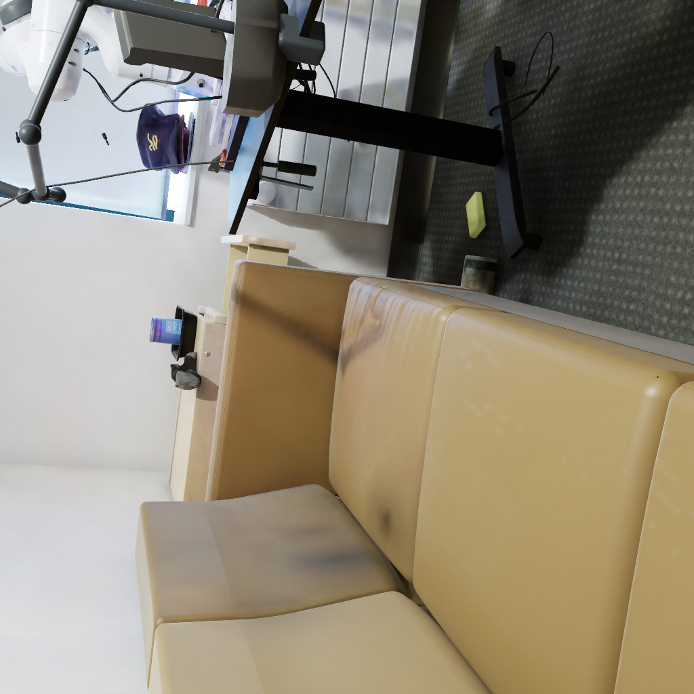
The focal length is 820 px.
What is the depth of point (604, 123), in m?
1.782
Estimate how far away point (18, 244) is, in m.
2.397
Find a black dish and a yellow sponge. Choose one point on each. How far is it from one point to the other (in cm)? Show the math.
Black dish: pixel (190, 322), depth ≈ 226.4 cm
Yellow sponge: pixel (472, 211), depth ≈ 232.6 cm
Gap across the image ≈ 84.9 cm
Depth gap = 232.6 − 226.4 = 6.2 cm
Total distance = √(gap across the image² + depth gap²) = √(84.9² + 6.2²) = 85.1 cm
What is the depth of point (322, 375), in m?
2.000
